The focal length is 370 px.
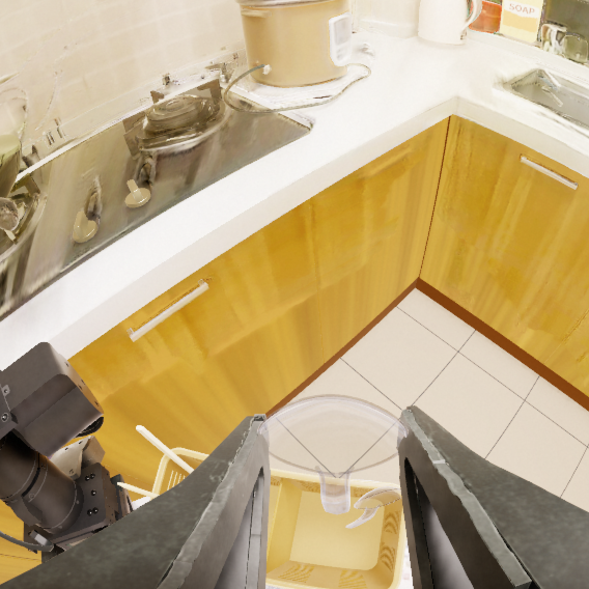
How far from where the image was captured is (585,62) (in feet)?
2.61

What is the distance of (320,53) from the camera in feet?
2.36

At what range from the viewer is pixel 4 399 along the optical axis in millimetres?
192

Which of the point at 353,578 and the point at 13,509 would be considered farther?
the point at 353,578

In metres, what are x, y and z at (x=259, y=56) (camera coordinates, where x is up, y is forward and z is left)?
(0.551, 0.746, 0.088)

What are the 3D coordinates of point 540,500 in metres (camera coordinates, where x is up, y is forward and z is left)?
(-0.032, 0.042, -0.036)

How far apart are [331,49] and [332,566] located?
0.93 meters

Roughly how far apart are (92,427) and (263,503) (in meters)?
0.23

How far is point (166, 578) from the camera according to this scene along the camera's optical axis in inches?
1.44

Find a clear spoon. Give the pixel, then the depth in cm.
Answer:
(324, 441), 10.8 cm

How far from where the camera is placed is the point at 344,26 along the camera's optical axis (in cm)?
68.9

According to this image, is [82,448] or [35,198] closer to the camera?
[82,448]

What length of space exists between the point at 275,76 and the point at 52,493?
0.87 m

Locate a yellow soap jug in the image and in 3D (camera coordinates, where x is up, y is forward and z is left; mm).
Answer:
(512, 21), at (950, 905, -773)

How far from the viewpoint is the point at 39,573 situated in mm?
31

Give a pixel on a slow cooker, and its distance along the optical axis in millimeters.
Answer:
(289,47), 699 millimeters

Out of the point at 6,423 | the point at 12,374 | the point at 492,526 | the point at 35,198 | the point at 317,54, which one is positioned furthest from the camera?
the point at 317,54

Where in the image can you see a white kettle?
[447,22]

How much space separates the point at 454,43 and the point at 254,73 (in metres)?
0.68

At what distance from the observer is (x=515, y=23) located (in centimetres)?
90.1

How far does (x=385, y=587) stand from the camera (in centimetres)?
21.3
